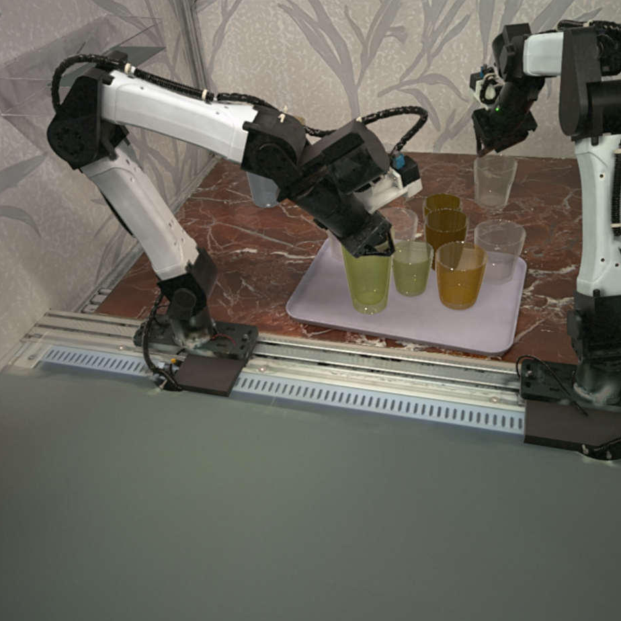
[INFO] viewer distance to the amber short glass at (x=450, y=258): 104 centimeters
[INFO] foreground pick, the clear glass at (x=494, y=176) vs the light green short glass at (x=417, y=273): the light green short glass
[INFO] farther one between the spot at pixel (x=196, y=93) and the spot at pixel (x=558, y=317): the spot at pixel (x=558, y=317)
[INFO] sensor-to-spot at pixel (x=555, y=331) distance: 98 centimeters
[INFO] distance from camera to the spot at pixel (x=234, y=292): 114 centimeters
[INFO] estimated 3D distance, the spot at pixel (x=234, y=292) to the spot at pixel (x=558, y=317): 56 centimeters
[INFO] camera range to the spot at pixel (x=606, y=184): 74 centimeters
